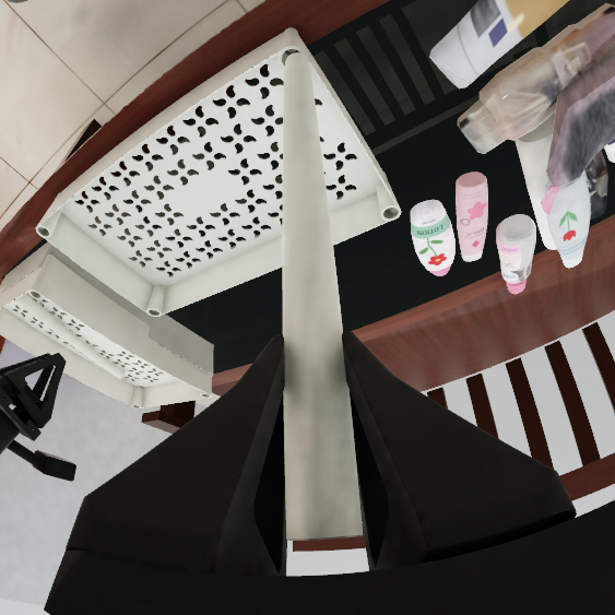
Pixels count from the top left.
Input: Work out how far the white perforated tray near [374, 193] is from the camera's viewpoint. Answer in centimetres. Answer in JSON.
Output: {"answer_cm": 37.2}
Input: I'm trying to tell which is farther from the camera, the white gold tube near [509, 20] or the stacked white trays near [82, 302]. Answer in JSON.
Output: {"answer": "stacked white trays"}
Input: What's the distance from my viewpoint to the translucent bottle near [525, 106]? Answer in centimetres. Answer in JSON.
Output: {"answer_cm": 26.8}
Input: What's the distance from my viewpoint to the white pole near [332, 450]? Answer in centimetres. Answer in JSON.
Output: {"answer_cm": 8.5}
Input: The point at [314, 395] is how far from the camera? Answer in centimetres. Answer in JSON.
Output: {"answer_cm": 9.2}
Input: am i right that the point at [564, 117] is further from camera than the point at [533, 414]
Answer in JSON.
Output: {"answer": false}
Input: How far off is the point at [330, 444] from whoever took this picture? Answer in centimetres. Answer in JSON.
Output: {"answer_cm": 8.6}
